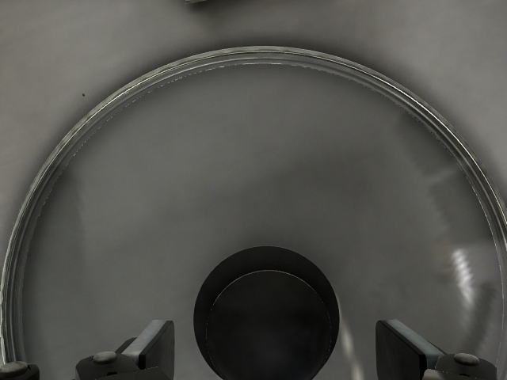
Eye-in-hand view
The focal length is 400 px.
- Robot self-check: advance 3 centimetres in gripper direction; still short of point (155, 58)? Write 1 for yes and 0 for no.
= 1
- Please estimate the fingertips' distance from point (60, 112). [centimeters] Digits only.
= 15.2
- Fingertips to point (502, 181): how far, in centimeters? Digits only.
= 14.6
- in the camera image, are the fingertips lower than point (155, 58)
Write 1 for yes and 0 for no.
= 1
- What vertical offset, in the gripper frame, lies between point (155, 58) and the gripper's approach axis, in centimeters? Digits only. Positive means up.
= 12.4
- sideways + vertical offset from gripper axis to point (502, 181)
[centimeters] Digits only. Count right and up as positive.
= 11.9, 6.2
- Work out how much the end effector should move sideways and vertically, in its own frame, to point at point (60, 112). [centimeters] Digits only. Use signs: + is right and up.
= -10.5, 9.6
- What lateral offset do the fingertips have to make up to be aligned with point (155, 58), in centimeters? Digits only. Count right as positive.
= -5.7
